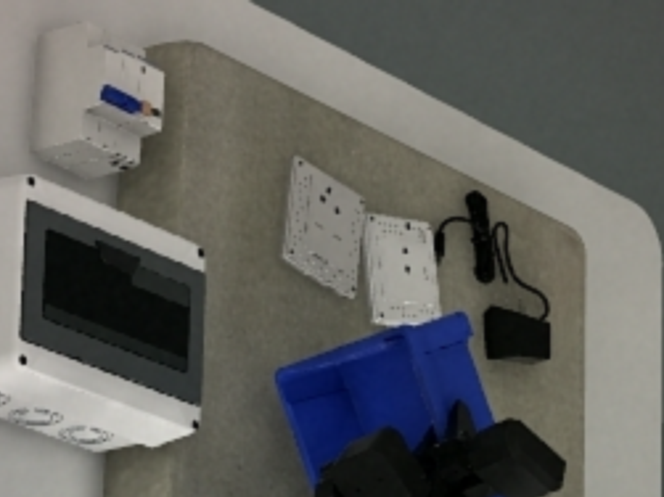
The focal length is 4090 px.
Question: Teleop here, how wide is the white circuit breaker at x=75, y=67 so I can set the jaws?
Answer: 0.09 m

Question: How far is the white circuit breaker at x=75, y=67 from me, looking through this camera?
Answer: 2.91 m

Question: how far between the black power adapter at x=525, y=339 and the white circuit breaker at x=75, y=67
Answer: 0.48 m

